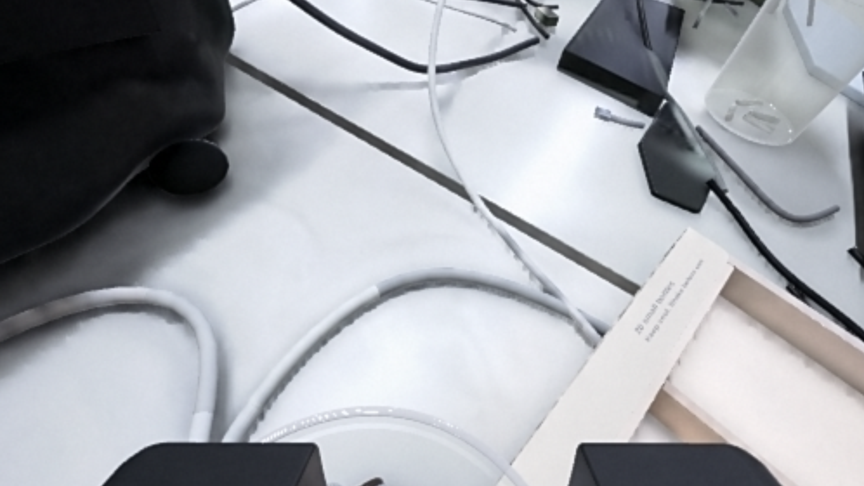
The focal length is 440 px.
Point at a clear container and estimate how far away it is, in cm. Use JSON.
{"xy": [771, 58], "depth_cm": 37.2}
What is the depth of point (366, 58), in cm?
39.5
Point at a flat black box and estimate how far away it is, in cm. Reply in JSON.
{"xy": [639, 73], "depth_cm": 41.8}
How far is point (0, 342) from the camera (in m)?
0.20
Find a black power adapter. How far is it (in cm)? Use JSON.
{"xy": [684, 158], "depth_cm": 37.1}
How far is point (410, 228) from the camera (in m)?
0.28
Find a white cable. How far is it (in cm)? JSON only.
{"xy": [209, 342], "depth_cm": 19.3}
